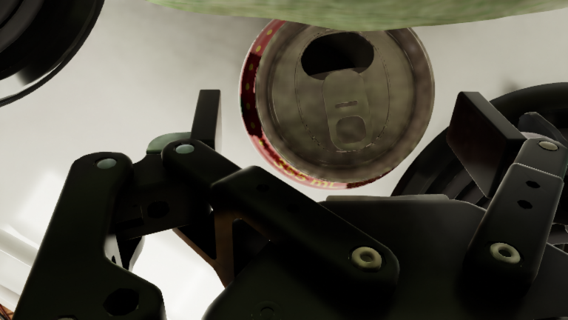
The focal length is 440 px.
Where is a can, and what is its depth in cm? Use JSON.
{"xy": [367, 103], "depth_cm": 13.6}
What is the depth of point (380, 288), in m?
0.073
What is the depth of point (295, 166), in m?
0.134
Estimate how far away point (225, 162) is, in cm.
10.7
